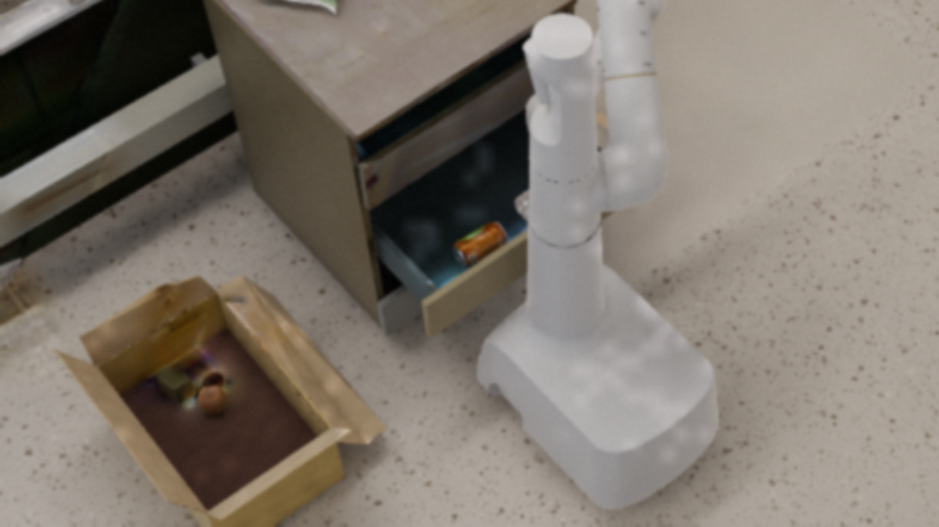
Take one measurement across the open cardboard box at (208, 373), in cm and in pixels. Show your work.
Physical size ≈ 61.6 cm
Edge pixels: (148, 293), (306, 503)
Size in the image = √((306 − 148)² + (503 − 293)²) = 263 px
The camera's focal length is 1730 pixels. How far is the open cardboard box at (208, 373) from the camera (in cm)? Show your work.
Depth = focal length × physical size ÷ size in the image = 1730 × 61.6 ÷ 263 = 405.2 cm
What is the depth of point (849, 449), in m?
4.143
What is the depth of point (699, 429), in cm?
398.4
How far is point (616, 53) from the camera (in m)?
3.596
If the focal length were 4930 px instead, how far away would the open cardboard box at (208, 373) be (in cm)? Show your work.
Depth = focal length × physical size ÷ size in the image = 4930 × 61.6 ÷ 263 = 1154.7 cm
